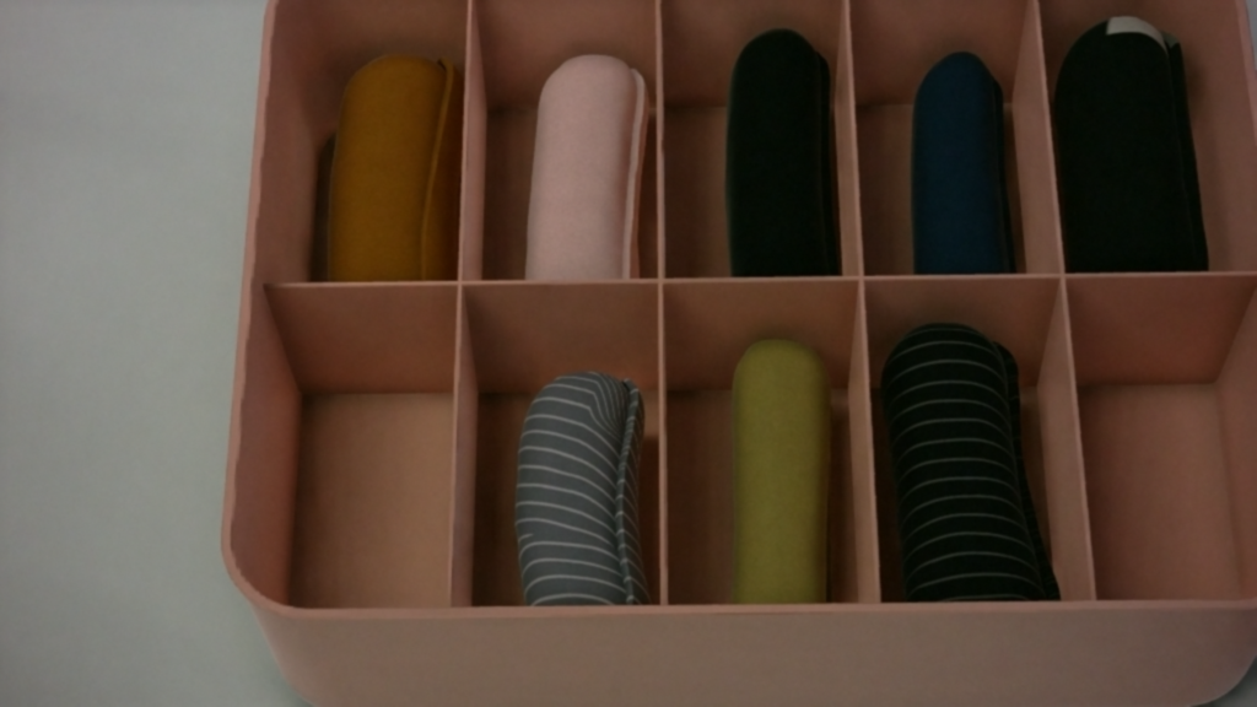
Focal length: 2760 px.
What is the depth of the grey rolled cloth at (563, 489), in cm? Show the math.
Physical span ≈ 3.6 cm
Edge pixels: (515, 491), (638, 487)
Apparent span = √((638 − 515)² + (491 − 487)²) = 123 px
Depth = focal length × physical span / apparent span = 2760 × 3.6 / 123 = 80.8 cm
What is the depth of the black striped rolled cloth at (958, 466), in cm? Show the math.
Physical span ≈ 4.0 cm
Edge pixels: (892, 474), (1022, 459)
Apparent span = √((1022 − 892)² + (474 − 459)²) = 131 px
Depth = focal length × physical span / apparent span = 2760 × 4.0 / 131 = 84.3 cm
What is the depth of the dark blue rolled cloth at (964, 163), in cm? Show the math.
Physical span ≈ 3.0 cm
Edge pixels: (911, 166), (1003, 162)
Apparent span = √((1003 − 911)² + (166 − 162)²) = 92 px
Depth = focal length × physical span / apparent span = 2760 × 3.0 / 92 = 90.0 cm
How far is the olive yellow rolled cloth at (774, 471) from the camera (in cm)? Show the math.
Physical span ≈ 2.9 cm
Edge pixels: (733, 471), (831, 471)
Apparent span = 831 − 733 = 98 px
Depth = focal length × physical span / apparent span = 2760 × 2.9 / 98 = 81.7 cm
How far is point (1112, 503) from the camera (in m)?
0.855
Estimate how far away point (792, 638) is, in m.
0.771
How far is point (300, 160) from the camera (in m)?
0.897
